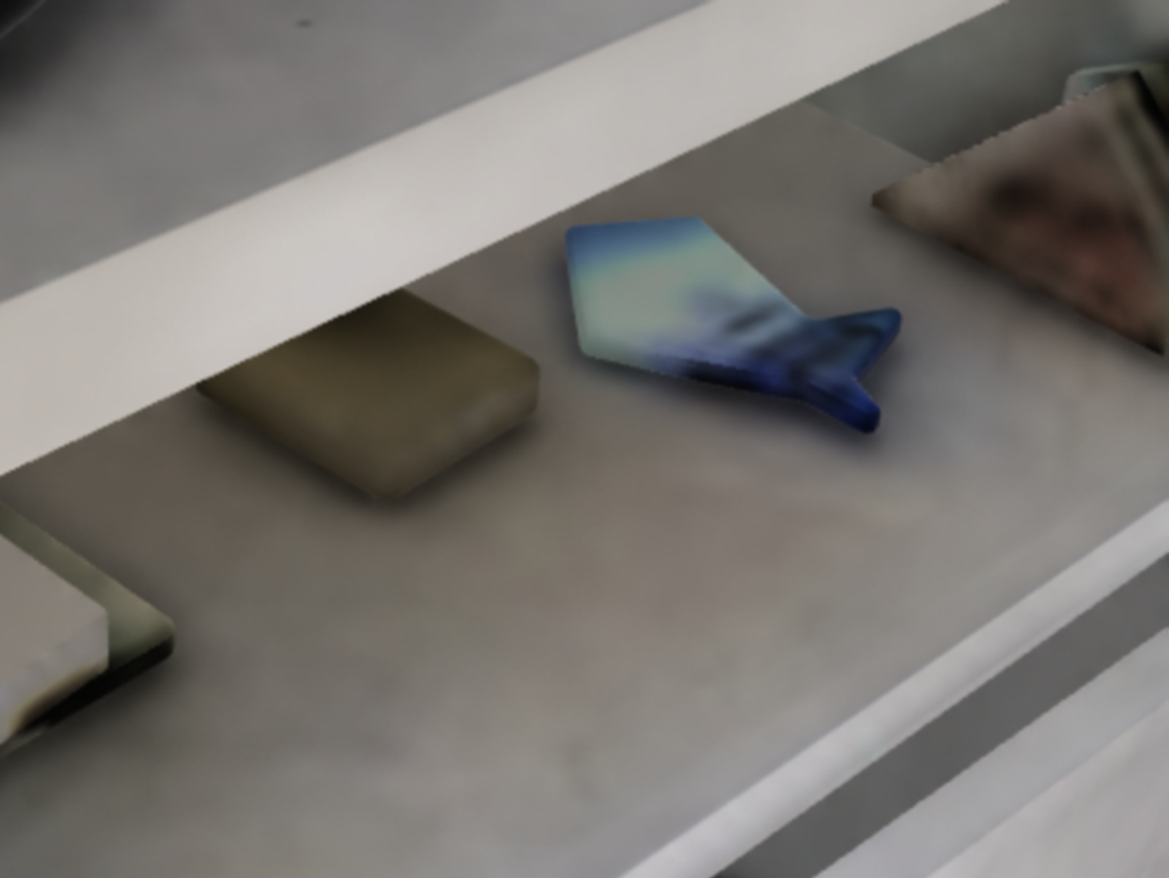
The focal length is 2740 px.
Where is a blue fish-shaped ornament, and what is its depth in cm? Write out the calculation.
Pixel: (757, 342)
Endpoints: (568, 265), (882, 354)
Size in the image = √((882 - 568)² + (354 - 265)²) = 326 px
Physical size ≈ 8.7 cm
Distance = focal length · physical size / size in the image = 2740 · 8.7 / 326 = 73.1 cm
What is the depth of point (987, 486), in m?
0.676
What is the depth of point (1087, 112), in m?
0.713
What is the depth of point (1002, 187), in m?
0.743
